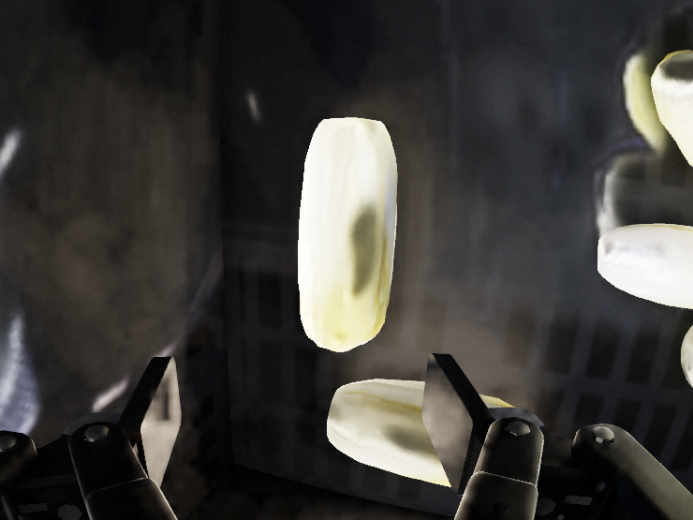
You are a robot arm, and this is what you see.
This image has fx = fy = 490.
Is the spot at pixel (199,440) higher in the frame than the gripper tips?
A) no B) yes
A
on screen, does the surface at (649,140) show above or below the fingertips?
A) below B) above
B
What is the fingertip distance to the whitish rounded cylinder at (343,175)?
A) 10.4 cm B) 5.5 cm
A
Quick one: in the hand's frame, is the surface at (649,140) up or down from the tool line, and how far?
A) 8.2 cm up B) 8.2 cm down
A
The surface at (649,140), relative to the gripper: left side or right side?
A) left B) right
B
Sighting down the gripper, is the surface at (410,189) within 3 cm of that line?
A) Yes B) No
B
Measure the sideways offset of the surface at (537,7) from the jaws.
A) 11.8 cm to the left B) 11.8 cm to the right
B
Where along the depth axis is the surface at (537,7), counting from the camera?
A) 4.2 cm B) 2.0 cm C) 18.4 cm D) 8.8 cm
C
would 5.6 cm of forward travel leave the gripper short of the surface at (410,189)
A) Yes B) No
A
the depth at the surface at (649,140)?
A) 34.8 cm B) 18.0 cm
B
